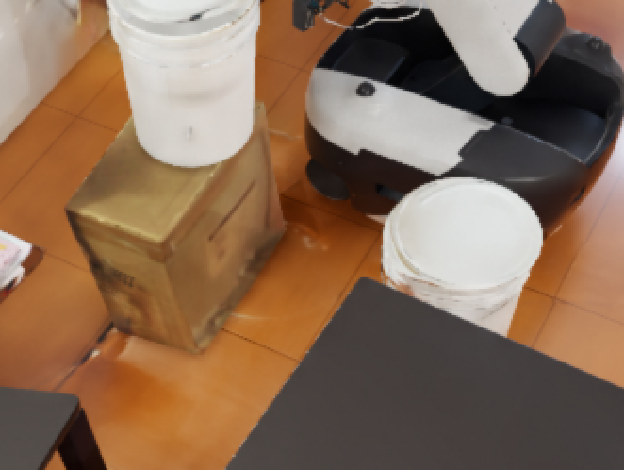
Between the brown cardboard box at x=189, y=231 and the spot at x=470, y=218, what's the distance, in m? about 0.60 m
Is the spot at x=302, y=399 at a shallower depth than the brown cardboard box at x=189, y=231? yes
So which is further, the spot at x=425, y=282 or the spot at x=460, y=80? the spot at x=460, y=80
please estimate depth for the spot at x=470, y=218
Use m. about 2.69 m
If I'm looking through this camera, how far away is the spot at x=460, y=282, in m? about 2.57 m
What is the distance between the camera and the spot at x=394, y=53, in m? about 3.29 m
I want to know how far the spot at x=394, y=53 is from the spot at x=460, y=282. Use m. about 0.92 m
